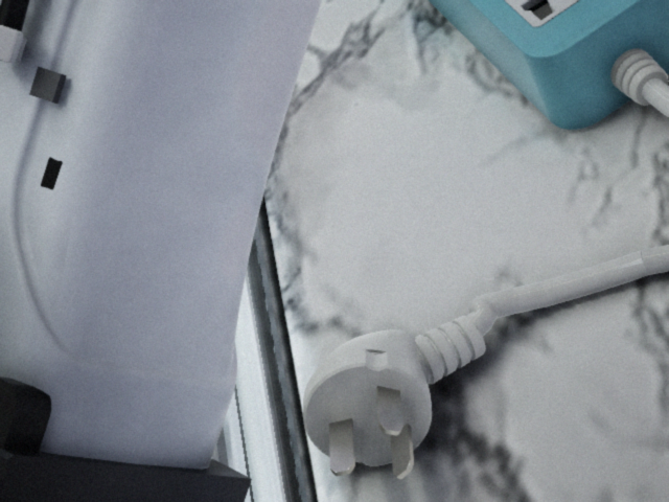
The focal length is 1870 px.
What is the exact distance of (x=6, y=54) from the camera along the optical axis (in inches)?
12.80

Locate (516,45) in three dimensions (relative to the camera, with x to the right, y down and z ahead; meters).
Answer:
(0.052, -0.059, 0.535)

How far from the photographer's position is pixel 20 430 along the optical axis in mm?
317

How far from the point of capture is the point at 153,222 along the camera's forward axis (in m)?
0.336

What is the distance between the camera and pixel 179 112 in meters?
0.336

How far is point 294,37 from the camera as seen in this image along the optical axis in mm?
353

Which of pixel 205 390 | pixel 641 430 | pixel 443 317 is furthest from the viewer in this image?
pixel 443 317

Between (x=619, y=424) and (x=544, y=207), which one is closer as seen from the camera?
(x=619, y=424)

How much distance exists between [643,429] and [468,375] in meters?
0.054

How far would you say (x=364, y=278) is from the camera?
0.543m

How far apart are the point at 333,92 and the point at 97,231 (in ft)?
0.928

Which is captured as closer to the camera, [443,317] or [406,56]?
[443,317]

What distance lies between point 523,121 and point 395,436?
120 millimetres

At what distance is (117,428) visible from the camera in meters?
0.334

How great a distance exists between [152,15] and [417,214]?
234 millimetres

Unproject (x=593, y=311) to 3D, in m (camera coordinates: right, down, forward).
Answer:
(0.069, 0.016, 0.502)

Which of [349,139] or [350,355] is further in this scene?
[349,139]

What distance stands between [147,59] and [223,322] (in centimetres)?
5.5

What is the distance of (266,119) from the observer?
35.3 centimetres

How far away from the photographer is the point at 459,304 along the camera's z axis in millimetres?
522

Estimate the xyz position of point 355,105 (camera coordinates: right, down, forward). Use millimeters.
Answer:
(7, -46, 594)

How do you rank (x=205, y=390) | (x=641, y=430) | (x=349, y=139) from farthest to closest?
(x=349, y=139) → (x=641, y=430) → (x=205, y=390)

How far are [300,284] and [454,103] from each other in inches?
3.03
